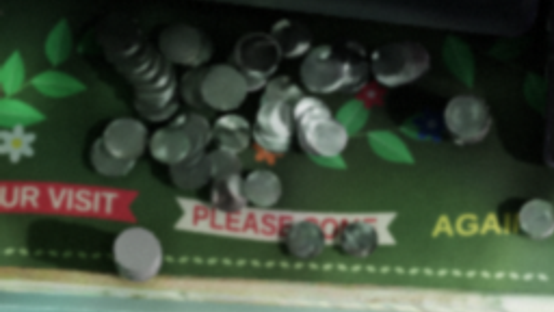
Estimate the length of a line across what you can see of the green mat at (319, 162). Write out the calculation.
True span ≈ 15.8 cm
Endpoints: (319, 13), (319, 281)
Span in pixels = 281 - 13 = 268 px
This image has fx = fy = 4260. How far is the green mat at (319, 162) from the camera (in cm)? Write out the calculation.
Depth = focal length · true span / span in pixels = 4260 · 15.8 / 268 = 251.1 cm
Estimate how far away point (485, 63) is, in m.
2.418
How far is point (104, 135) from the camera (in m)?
2.380
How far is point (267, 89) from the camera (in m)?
2.396
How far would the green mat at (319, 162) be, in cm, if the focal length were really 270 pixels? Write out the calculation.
Depth = focal length · true span / span in pixels = 270 · 15.8 / 268 = 15.9 cm
